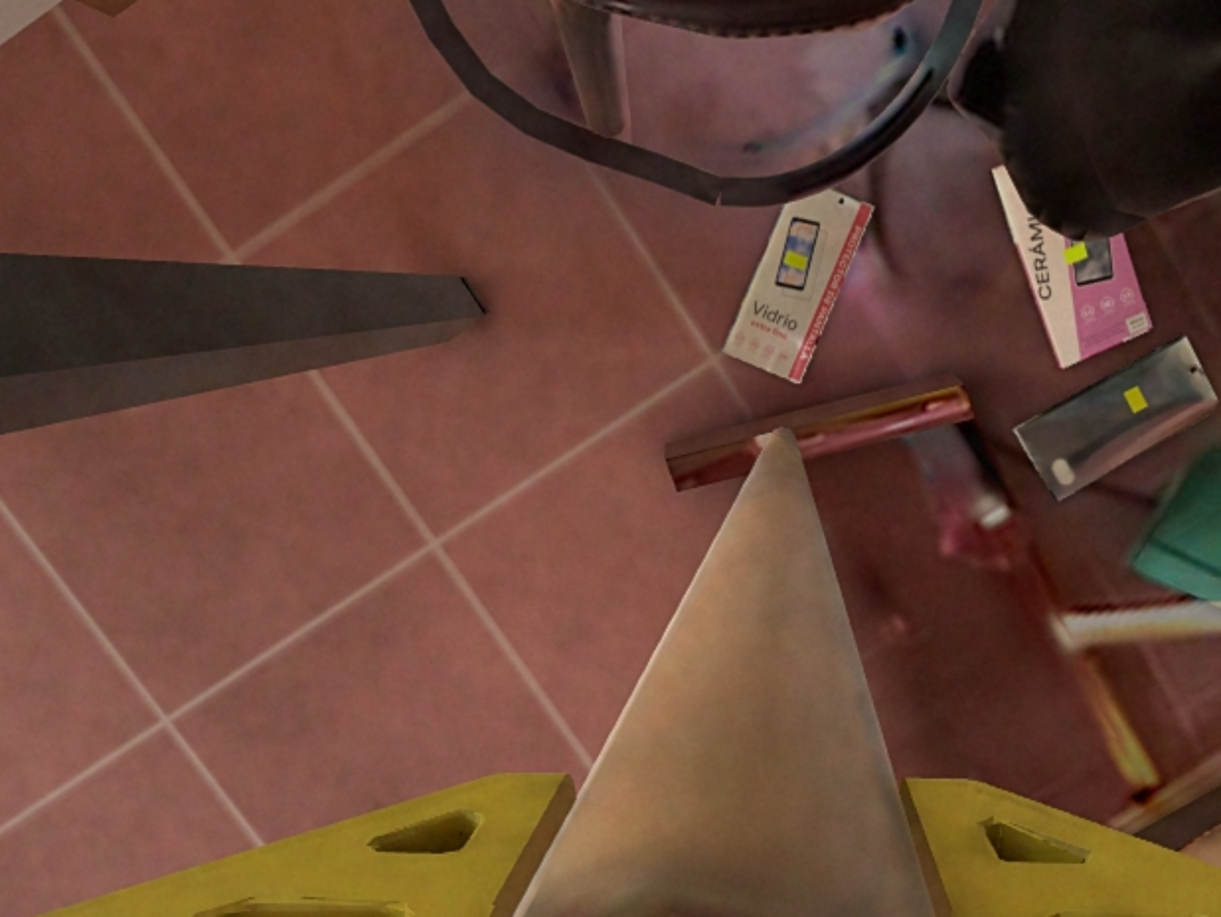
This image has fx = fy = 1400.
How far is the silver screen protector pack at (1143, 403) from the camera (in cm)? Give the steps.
Real span ≈ 17.3 cm
Endpoints: (1035, 464), (1203, 371)
Span in pixels = √((1203 - 1035)² + (464 - 371)²) = 192 px
Distance = focal length · real span / span in pixels = 1400 · 17.3 / 192 = 126.1 cm
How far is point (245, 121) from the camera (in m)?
1.23
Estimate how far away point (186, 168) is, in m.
1.24
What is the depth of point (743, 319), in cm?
126.6
